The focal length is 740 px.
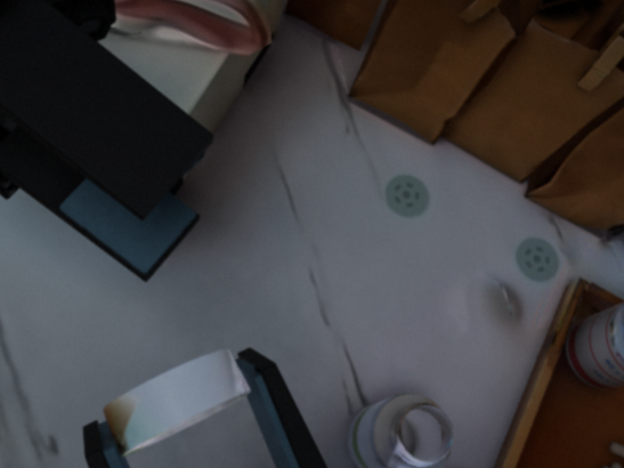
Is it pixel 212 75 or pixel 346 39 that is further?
pixel 346 39

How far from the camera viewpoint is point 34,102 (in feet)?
0.62

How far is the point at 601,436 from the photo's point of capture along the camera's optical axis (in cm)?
52.4

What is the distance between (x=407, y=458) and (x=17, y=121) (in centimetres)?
30.2

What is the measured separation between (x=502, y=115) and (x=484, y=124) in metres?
0.02

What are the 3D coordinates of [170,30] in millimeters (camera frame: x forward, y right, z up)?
(468, -90, 130)

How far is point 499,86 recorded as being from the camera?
0.50 m

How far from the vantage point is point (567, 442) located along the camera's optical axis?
0.52m

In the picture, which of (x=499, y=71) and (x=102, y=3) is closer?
(x=102, y=3)

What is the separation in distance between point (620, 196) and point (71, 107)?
1.446 feet

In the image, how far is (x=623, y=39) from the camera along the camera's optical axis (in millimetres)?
412

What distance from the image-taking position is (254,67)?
56.9 centimetres

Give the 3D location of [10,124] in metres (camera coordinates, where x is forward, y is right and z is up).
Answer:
(0.275, -0.113, 0.041)

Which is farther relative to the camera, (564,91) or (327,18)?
(327,18)

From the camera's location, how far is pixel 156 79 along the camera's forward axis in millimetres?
456

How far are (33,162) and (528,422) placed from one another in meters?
0.38

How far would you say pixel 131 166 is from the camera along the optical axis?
19.3 centimetres
